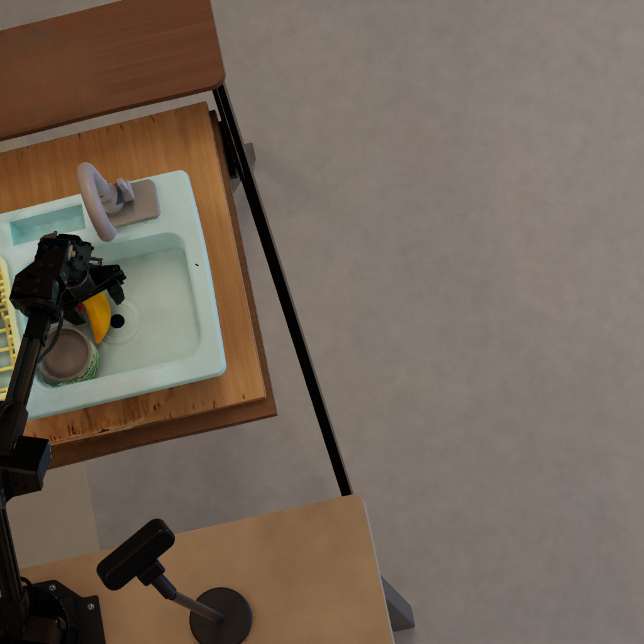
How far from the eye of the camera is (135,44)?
2668mm

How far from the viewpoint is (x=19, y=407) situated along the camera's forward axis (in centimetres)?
238.8

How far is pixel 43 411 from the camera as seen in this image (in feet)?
8.506

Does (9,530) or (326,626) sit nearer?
(9,530)

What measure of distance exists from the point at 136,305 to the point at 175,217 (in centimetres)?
12.6

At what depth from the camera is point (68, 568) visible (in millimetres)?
2648

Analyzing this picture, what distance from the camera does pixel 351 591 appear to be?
259.6 cm

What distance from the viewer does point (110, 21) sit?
2680 millimetres

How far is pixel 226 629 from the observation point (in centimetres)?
259.6

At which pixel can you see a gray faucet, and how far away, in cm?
(113, 195), 259.0 cm

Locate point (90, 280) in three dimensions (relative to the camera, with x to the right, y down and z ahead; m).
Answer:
(-0.273, -0.049, 2.563)

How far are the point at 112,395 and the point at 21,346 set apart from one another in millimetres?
191

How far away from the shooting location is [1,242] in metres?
2.647

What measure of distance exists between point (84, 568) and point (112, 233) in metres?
0.438

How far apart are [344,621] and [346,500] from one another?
0.144 m

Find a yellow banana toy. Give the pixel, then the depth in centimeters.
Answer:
(100, 311), 264.2 centimeters

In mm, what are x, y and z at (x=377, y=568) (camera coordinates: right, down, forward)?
(67, 296, 2599)
